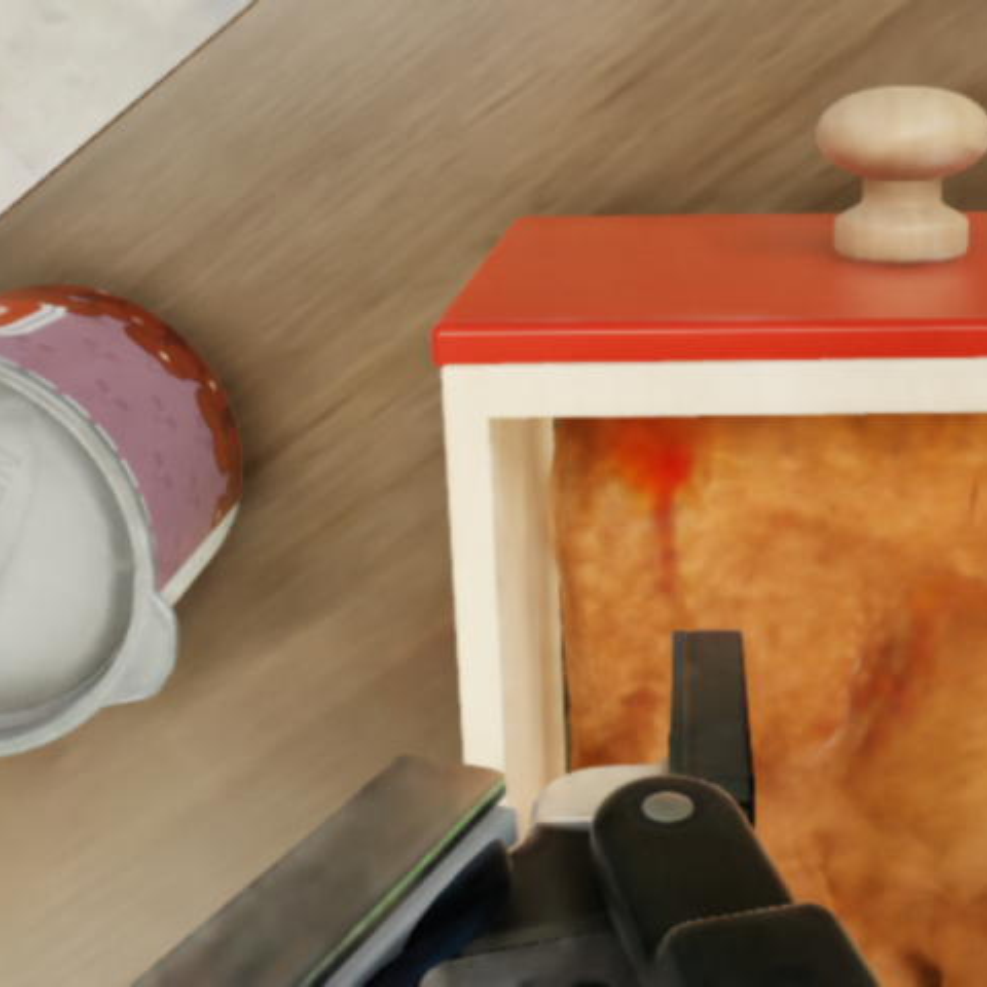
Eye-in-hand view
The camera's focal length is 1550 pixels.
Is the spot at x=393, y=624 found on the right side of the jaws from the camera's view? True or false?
False
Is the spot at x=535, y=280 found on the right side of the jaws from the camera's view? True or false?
False
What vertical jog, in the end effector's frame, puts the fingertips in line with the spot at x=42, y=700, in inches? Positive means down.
1.2
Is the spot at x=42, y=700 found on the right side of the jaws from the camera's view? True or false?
False
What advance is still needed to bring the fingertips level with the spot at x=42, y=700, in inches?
2.5
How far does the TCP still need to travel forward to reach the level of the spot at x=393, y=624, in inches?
4.4
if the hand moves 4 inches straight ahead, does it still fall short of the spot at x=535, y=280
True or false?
False
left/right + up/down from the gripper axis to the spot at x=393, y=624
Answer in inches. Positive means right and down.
[-3.1, 1.5]
